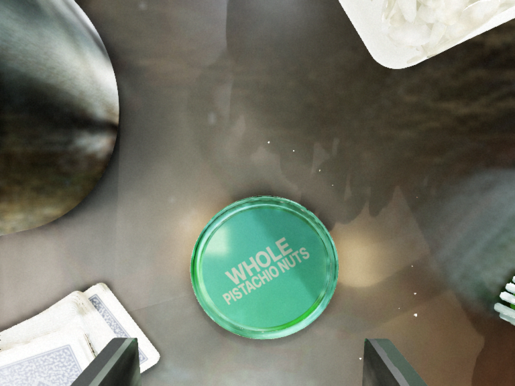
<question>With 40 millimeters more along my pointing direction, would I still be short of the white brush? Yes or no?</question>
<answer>No</answer>
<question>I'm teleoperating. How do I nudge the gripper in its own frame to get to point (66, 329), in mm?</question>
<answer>105 left / 20 down / 22 forward</answer>
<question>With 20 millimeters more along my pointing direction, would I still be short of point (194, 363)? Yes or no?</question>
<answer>Yes</answer>
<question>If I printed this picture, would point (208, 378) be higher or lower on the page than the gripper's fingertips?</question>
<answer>Lower</answer>
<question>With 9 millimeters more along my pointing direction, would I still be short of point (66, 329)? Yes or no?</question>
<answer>Yes</answer>
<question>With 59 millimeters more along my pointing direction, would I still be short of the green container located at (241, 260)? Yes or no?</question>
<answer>No</answer>
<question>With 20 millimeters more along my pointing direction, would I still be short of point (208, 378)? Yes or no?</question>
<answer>Yes</answer>
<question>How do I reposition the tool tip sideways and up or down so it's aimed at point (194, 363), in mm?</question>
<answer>39 left / 56 down</answer>
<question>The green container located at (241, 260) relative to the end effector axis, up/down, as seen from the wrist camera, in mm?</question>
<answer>17 up</answer>
